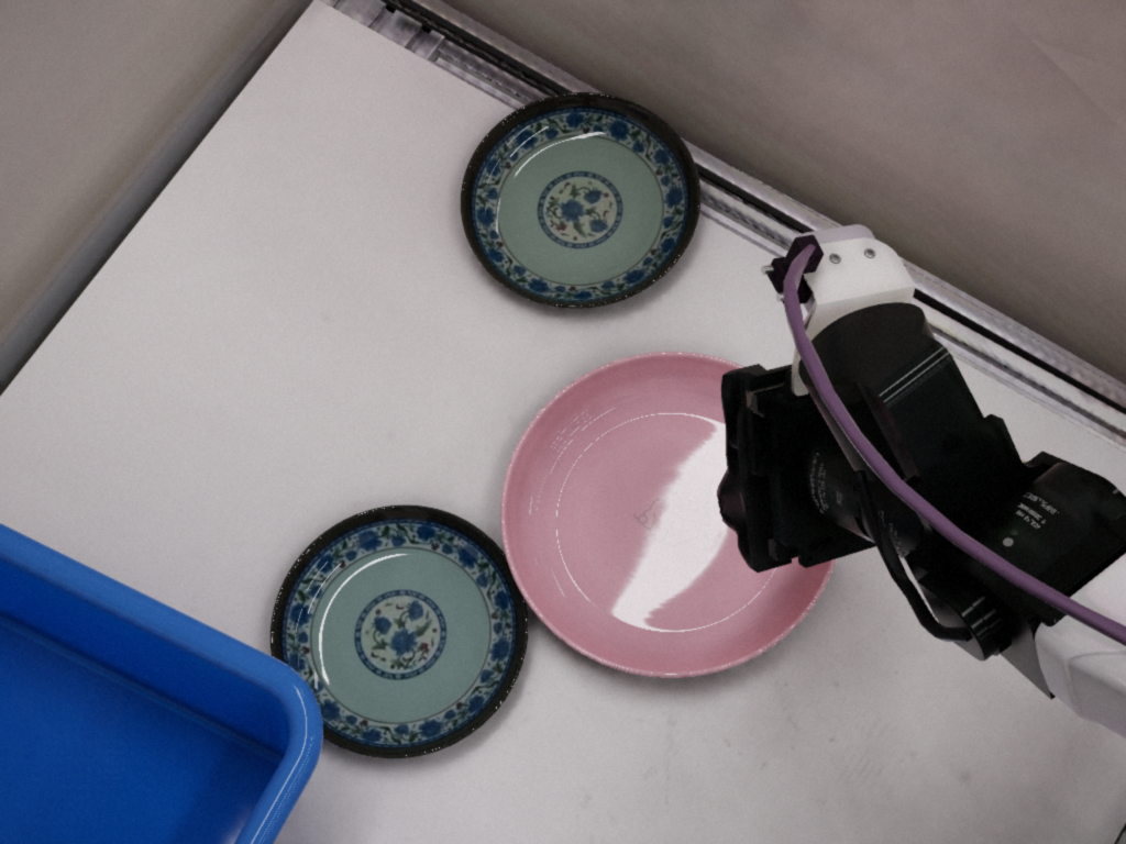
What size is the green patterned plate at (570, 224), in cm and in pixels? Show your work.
Real span ≈ 15.0 cm
Edge pixels: (461, 200), (700, 200)
Span in the image = 700 − 461 = 239 px
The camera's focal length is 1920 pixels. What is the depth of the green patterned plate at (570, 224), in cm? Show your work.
Depth = focal length × real span ÷ span in the image = 1920 × 15.0 ÷ 239 = 120.5 cm
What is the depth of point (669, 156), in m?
1.219
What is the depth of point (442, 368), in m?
1.190
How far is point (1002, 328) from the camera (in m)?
1.220
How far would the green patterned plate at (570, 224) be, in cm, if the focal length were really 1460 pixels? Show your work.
Depth = focal length × real span ÷ span in the image = 1460 × 15.0 ÷ 239 = 91.6 cm
